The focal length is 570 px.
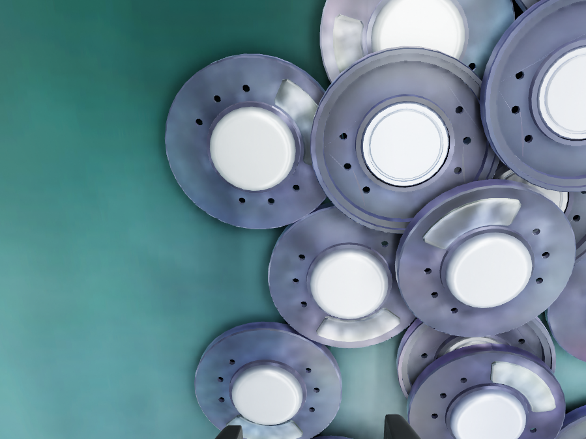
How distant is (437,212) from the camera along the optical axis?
0.110 metres

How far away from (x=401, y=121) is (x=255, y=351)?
6.7cm

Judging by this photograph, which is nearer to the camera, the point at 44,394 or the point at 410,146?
the point at 410,146

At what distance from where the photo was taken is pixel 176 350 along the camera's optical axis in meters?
0.146

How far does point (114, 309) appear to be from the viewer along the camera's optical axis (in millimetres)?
143

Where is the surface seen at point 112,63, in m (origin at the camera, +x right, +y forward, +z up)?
(-0.037, 0.119, 0.032)

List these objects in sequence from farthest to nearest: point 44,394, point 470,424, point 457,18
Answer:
1. point 44,394
2. point 470,424
3. point 457,18

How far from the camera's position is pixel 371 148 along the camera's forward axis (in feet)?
0.366

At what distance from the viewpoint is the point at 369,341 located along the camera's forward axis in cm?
13.6

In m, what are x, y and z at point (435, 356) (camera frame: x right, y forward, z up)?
(0.034, 0.135, -0.033)

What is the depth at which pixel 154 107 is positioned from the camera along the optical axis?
0.400ft

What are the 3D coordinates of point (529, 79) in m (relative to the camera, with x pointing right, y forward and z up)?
(0.044, 0.102, 0.026)

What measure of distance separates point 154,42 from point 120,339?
7.4 centimetres

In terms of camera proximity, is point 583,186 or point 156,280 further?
point 156,280

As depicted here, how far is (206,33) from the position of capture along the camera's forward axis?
11.5 centimetres

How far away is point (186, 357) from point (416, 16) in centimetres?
9.8

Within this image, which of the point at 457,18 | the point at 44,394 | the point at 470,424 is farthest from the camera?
the point at 44,394

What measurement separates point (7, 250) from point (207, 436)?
0.070 m

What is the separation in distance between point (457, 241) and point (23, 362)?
114 millimetres

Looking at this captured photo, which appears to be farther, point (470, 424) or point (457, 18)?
point (470, 424)

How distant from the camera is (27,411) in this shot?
0.519ft

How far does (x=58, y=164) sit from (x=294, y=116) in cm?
5.4

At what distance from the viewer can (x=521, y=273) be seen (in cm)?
11.3
